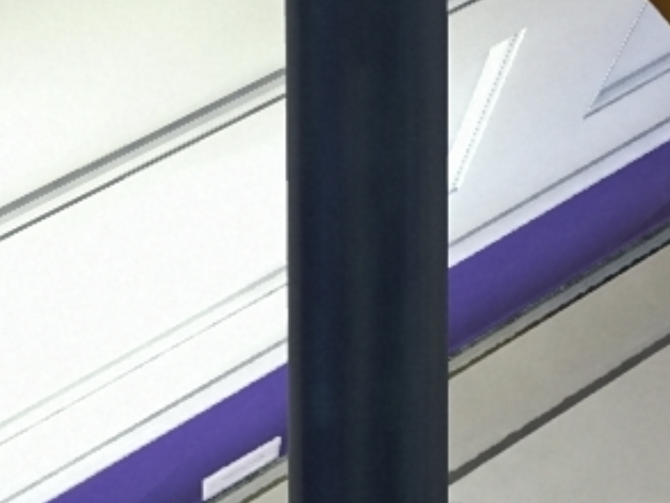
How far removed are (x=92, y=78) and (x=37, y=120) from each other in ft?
0.15

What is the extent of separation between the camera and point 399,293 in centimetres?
9.1

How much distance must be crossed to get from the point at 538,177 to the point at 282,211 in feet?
1.50

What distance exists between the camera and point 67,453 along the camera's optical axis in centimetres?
147.2

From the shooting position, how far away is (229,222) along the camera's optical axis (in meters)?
1.27

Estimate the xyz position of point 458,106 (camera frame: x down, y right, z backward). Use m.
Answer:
(-0.140, 0.120, -1.379)

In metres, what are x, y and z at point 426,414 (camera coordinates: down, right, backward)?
(0.011, 0.006, -0.092)

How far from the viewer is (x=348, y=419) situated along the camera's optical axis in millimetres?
91

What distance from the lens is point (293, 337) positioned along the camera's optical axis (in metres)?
0.09

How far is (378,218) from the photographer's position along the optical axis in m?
0.09

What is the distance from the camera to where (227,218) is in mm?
1264

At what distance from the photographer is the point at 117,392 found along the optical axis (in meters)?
1.41

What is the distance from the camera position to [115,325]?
130.9cm

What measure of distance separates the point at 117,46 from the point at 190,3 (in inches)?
2.22

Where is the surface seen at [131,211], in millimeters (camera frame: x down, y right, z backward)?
(-31, -158, -1105)
